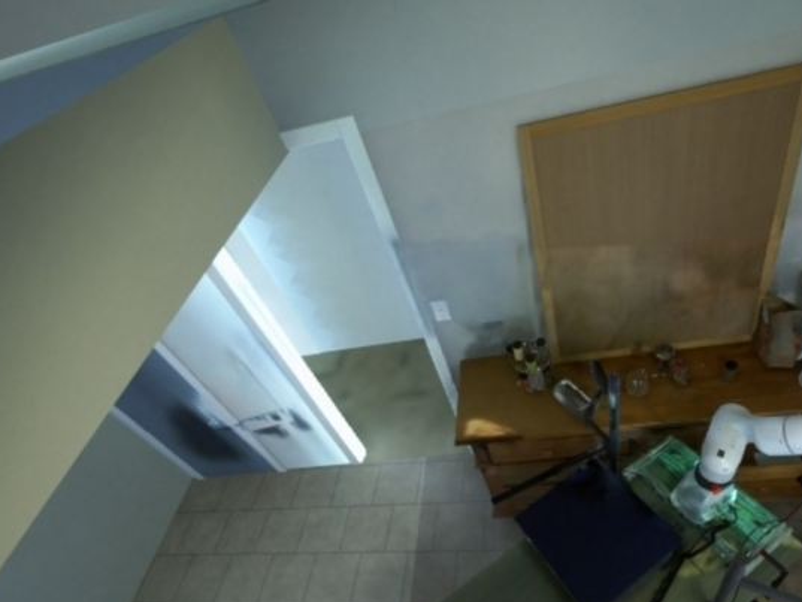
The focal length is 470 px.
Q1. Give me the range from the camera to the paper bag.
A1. 6 feet.

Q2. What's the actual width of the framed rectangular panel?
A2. 3 feet.

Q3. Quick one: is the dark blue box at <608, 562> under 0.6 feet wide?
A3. Nope.

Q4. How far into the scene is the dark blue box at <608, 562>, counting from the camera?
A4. 5 feet.

